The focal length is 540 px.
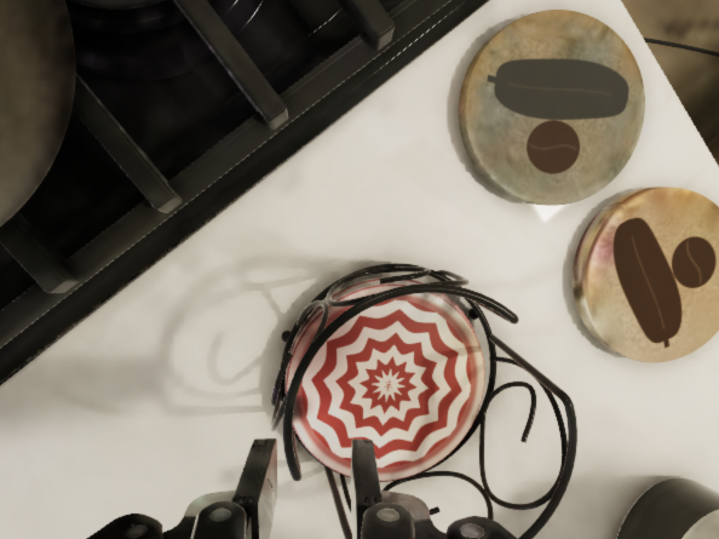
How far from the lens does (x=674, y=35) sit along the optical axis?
4.199 ft

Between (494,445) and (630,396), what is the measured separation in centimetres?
8.5

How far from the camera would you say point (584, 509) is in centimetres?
32.9

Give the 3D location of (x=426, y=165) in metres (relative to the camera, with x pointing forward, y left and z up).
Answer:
(0.278, -0.034, 0.054)

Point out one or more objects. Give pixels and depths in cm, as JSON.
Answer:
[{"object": "wire caddy", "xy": [322, 337], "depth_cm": 19.7}, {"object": "coaster", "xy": [656, 247], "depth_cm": 29.9}]

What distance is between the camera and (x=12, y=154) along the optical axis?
0.514 ft

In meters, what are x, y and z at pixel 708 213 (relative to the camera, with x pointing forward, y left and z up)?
(0.302, -0.189, 0.031)

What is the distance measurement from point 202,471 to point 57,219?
0.485 ft

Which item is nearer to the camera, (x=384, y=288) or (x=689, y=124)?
(x=384, y=288)

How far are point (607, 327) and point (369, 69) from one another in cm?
18.6

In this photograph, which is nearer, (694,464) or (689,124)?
(689,124)

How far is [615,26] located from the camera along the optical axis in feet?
0.936

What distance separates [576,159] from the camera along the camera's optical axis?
28.2cm

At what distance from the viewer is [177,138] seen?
271mm

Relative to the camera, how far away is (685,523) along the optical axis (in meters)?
0.296

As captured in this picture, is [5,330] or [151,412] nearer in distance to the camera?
[5,330]

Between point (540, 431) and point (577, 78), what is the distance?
0.632 ft

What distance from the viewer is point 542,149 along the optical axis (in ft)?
0.911
